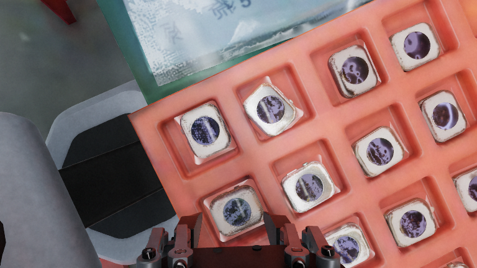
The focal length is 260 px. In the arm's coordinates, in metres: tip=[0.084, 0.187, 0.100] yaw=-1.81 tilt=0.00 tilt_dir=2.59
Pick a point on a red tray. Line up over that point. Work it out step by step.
Red tray: at (310, 79)
Going straight down, the gripper lands at: (232, 211)
Error right in the picture: about 0.071 m
Error up in the picture: about 0.121 m
Picture right, in the arm's axes = (cos(yaw), sin(yaw)) = (cos(-1.81), sin(-1.81)) = (-0.237, -0.972)
Picture up, in the arm's axes = (-sin(yaw), cos(yaw)) = (0.972, -0.237)
Move = error right * picture right + error up * picture up = 0.071 * (-0.237, -0.972) + 0.121 * (0.972, -0.237) = (0.101, -0.098) m
Target = tip + move = (0.084, 0.187) + (0.101, -0.098) = (0.185, 0.089) m
Length of the move = sqrt(0.101^2 + (-0.098)^2) = 0.141 m
Lined up to begin with (within 0.02 m)? 0.141 >= 0.02, so no
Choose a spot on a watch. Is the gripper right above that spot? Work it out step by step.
Watch: at (197, 127)
Going straight down, the gripper lands at: (232, 211)
Error right in the picture: about -0.032 m
Error up in the picture: about 0.077 m
Picture right, in the arm's axes = (cos(yaw), sin(yaw)) = (cos(-1.81), sin(-1.81)) = (-0.237, -0.972)
Picture up, in the arm's axes = (-sin(yaw), cos(yaw)) = (0.972, -0.237)
Move = error right * picture right + error up * picture up = -0.032 * (-0.237, -0.972) + 0.077 * (0.972, -0.237) = (0.082, 0.013) m
Target = tip + move = (0.084, 0.187) + (0.082, 0.013) = (0.166, 0.200) m
Length of the move = sqrt(0.082^2 + 0.013^2) = 0.083 m
Lined up (within 0.02 m)? 0.083 >= 0.02, so no
